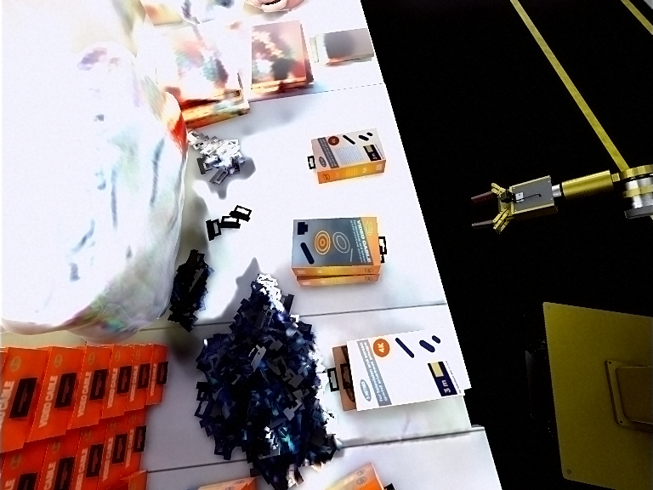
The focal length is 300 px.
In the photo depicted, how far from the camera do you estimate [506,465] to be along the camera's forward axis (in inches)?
41.84

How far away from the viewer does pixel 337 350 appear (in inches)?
20.14

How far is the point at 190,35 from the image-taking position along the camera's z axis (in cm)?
84.1

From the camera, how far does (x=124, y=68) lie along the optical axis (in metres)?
0.509

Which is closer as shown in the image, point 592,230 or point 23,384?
point 23,384

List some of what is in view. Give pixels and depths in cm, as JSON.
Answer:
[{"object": "plastic bag", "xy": [104, 236], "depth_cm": 40.2}, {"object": "video cable box", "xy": [351, 257], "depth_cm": 52.9}]

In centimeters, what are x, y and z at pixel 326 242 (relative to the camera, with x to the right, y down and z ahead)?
(-0.1, -0.5, 54.4)

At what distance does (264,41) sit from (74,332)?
878 mm

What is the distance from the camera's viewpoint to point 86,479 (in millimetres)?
400

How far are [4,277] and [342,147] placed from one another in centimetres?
60.5

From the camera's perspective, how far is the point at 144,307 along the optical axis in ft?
1.560

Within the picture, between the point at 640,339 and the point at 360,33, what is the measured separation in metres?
1.297

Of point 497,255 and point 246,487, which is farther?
point 497,255

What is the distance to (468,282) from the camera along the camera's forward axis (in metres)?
1.337

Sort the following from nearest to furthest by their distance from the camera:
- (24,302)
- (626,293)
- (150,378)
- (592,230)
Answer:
(24,302)
(150,378)
(626,293)
(592,230)

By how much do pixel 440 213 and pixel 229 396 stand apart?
1290mm

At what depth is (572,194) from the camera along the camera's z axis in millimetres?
715

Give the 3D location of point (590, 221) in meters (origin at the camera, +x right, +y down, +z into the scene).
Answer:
(1.255, -0.111, 1.415)
